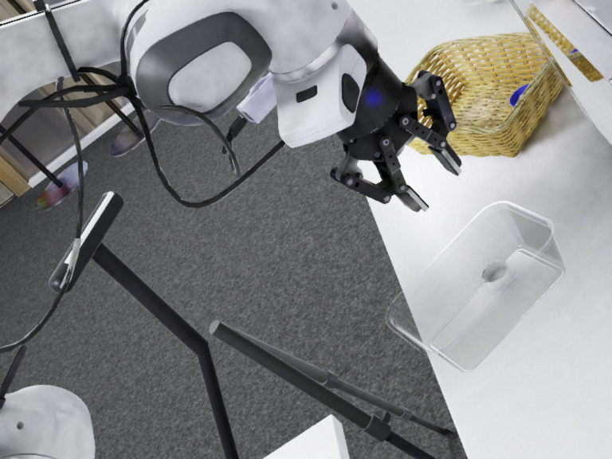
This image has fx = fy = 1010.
(1) Which lies at a shorter distance from the camera: the wicker basket located at (469, 138) or the point at (204, 359)?
Solution: the wicker basket located at (469, 138)
(2) Tell me how far it is between the point at (389, 221) and the clear plastic container located at (445, 289).
Solution: 0.216 meters
(3) I'd like the distance from the camera to the clear plastic container located at (445, 289).
Solution: 1.029 meters
(4) Between the wicker basket located at (469, 138) and the point at (92, 63), how far is it?
Solution: 0.459 meters
(5) Looking from the camera, how much further away is the point at (119, 205) than the white cap located at (495, 270)?
Solution: 0.430 meters
(6) Which is more close to camera, the point at (371, 326) or the point at (389, 221)?
Solution: the point at (389, 221)
(7) Need to know the nearer one: the point at (29, 409) or the point at (428, 378).
Solution: the point at (29, 409)
